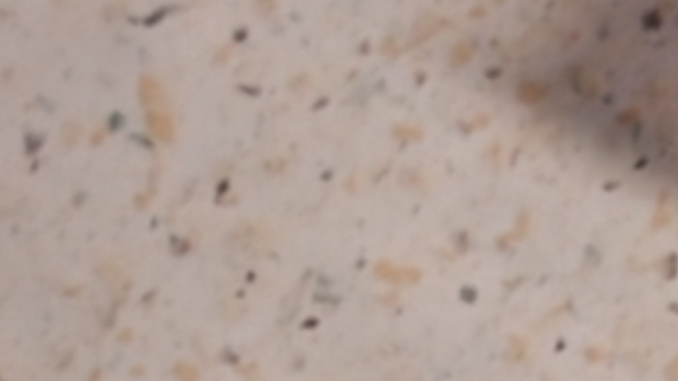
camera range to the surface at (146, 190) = 14.4 cm
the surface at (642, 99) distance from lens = 14.3 cm
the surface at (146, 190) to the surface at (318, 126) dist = 2.1 cm
